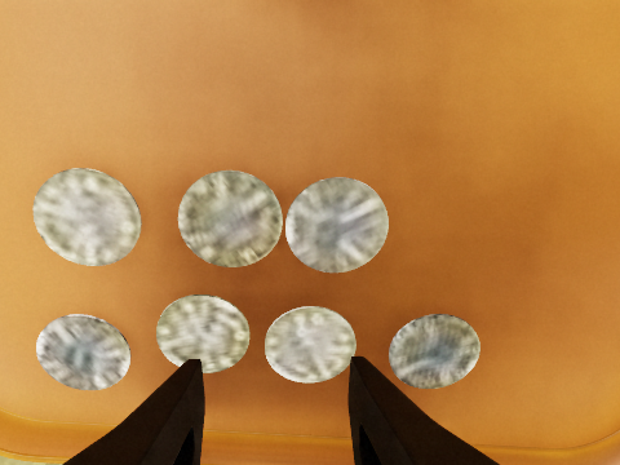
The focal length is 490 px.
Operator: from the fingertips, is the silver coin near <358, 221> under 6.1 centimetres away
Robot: Yes.
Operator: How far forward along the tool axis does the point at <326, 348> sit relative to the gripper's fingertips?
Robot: Looks like 2.1 centimetres.
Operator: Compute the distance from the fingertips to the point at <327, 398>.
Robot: I'd put it at 3.9 centimetres.
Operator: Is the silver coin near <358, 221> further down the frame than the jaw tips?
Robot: No.
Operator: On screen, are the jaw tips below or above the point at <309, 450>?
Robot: The jaw tips appear above the point at <309, 450> in the 2D image.
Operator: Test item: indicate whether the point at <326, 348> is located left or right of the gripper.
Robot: right
